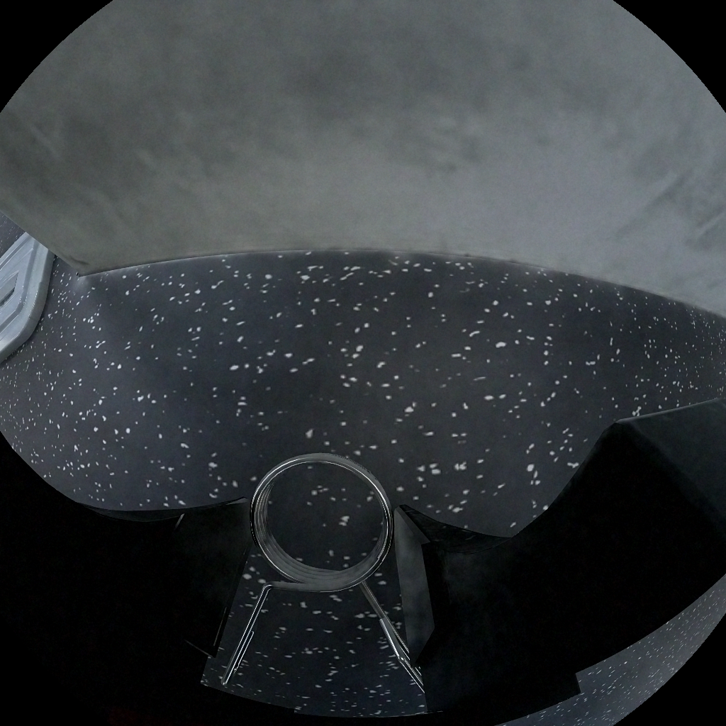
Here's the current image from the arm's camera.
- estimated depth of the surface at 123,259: 20.2cm
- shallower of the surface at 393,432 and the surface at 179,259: the surface at 393,432
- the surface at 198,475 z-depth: 17.2cm
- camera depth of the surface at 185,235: 18.7cm
